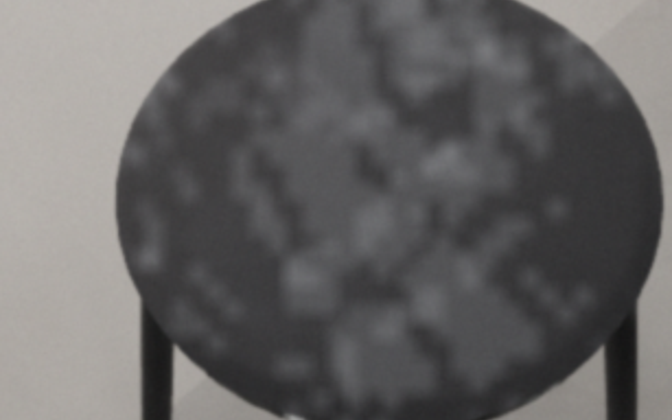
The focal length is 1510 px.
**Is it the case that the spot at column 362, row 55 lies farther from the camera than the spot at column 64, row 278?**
Nope.

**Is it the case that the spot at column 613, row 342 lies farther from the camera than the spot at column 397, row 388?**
Yep.

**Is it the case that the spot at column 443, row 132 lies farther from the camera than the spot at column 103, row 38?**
Nope.

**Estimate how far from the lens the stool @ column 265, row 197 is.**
89.6 cm.

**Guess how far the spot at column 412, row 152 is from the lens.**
91.1 cm.

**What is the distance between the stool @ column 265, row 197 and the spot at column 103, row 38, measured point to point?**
71.6 cm.

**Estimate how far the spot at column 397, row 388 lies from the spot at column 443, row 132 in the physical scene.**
17.4 cm.

